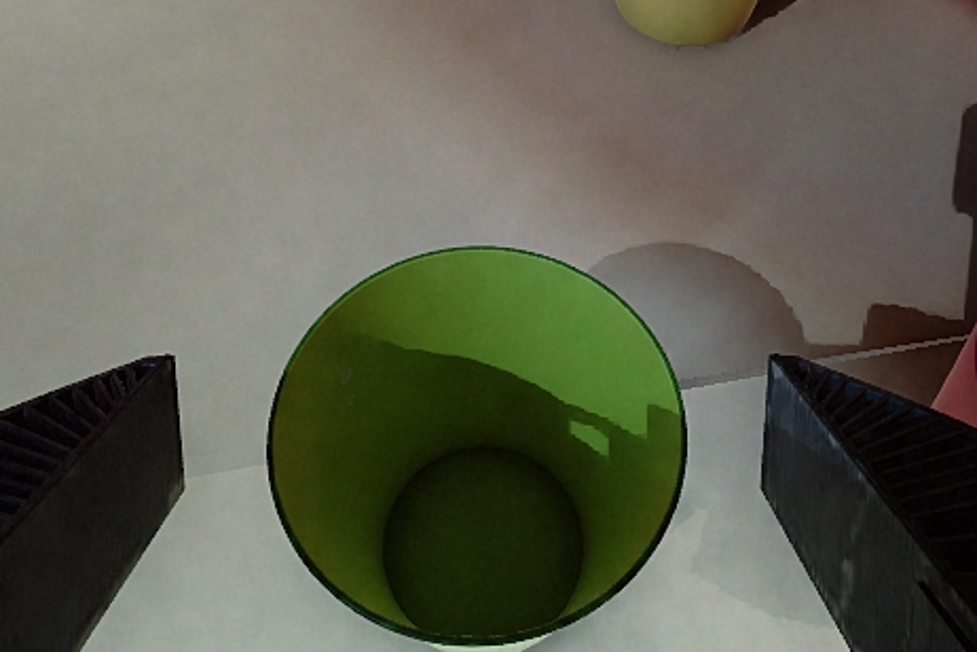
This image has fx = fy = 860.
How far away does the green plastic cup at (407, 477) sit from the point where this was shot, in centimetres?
22.7
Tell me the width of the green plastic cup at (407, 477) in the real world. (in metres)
0.076
